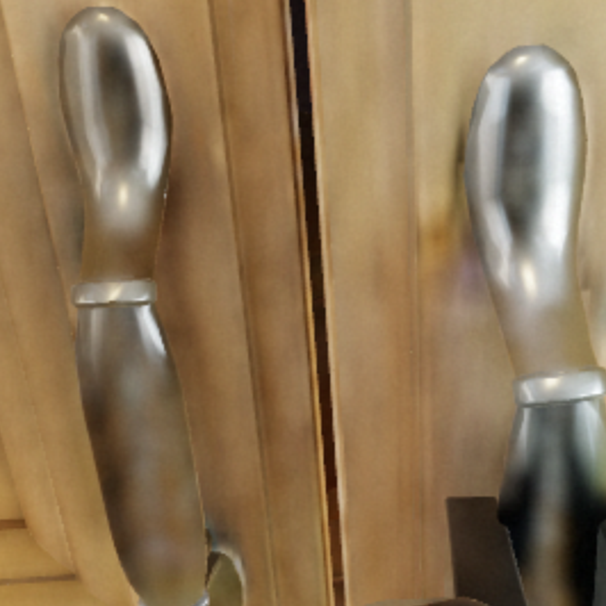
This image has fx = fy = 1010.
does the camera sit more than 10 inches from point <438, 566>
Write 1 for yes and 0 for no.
0
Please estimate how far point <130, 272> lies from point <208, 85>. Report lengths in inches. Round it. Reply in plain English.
Close to 1 inch.
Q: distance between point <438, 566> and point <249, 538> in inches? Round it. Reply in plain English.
Roughly 2 inches.
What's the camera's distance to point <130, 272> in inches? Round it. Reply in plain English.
6 inches, roughly.
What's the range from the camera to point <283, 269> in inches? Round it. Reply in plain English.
7 inches.
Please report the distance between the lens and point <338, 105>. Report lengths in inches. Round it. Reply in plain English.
Approximately 5 inches.
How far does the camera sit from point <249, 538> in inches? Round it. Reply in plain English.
It's roughly 8 inches from the lens.
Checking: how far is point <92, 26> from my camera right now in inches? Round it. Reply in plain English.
That's 5 inches.
